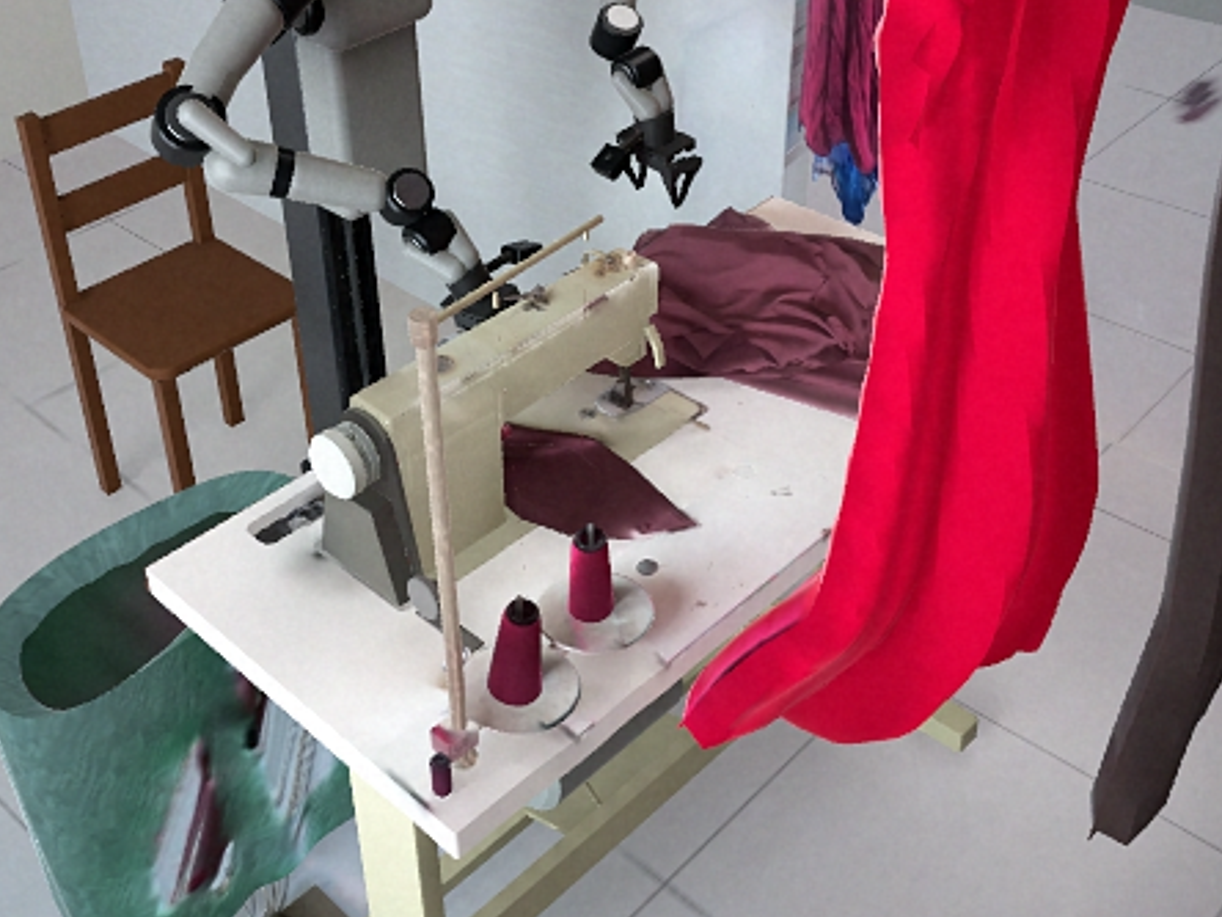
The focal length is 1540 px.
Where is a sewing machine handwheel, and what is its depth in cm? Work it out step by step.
Position in the image: (353, 455)
Edge pixels: (329, 429), (360, 491)
Size in pixels = sqrt((360 - 329)^2 + (491 - 429)^2) = 69 px
Physical size ≈ 7.4 cm
Depth = focal length * physical size / size in pixels = 1540 * 7.4 / 69 = 165.2 cm
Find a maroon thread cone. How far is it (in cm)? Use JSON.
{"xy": [505, 678], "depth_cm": 150.9}
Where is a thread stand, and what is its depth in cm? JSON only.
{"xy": [449, 739], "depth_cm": 148.9}
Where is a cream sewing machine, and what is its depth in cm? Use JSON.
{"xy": [560, 342], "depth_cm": 181.4}
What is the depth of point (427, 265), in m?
1.949
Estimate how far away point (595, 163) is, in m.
2.137
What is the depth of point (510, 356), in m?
1.762
